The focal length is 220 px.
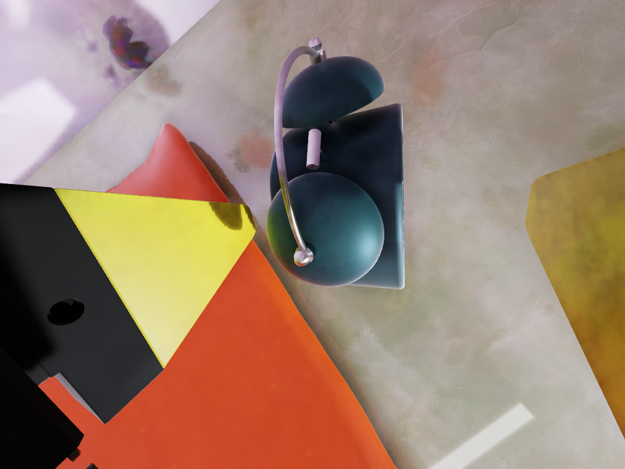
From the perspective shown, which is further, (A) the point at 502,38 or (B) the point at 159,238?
(A) the point at 502,38

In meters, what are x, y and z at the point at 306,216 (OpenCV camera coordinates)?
(-0.003, -0.005, 0.062)

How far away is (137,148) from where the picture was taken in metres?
0.201

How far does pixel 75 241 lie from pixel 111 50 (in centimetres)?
25.8

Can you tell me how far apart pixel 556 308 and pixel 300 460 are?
163 mm

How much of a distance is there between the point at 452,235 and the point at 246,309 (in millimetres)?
137

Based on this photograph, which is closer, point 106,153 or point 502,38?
point 502,38

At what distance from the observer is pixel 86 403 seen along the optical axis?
0.170 feet

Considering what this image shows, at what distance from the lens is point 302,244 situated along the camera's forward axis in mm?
60

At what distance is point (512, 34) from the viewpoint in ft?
0.532

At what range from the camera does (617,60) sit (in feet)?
0.488

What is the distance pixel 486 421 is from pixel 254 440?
130 millimetres

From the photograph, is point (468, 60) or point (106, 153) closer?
point (468, 60)

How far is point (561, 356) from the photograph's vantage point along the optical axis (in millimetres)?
126

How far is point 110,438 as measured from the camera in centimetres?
14.8

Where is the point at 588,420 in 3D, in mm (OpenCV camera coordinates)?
(137, 93, 120)

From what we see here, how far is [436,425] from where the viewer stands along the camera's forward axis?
129 millimetres
